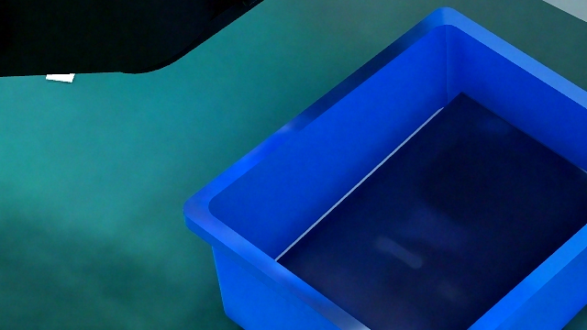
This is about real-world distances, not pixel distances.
point (412, 36) to point (252, 67) straight line - 3.8 inches.
point (407, 307) z distance from camera - 34.5 inches.
direct distance point (407, 307)–point (580, 313) - 3.1 inches.
depth at point (252, 67) - 39.3 inches.
sensor-to-point (412, 36) distance - 36.6 inches.
